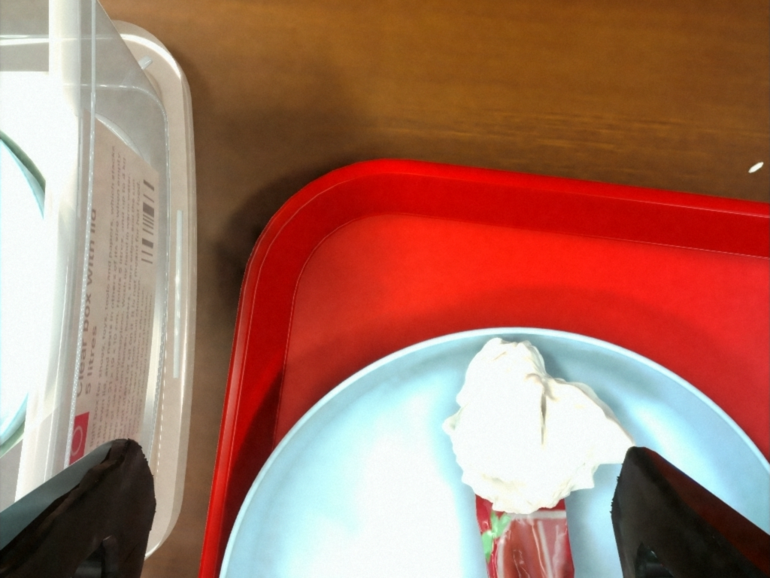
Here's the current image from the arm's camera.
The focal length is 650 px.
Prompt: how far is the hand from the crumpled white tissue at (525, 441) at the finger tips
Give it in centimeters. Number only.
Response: 9.8

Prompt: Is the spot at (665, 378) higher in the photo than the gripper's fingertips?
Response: yes

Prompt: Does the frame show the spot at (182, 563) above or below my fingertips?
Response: below

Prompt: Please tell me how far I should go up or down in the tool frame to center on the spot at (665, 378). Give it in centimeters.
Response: 5.3 down

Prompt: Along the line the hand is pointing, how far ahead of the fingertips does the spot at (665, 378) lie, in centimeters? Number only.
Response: 9.2

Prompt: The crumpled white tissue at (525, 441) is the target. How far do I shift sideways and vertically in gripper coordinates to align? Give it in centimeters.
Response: 4.0 to the right, 5.7 down

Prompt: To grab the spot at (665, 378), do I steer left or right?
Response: right

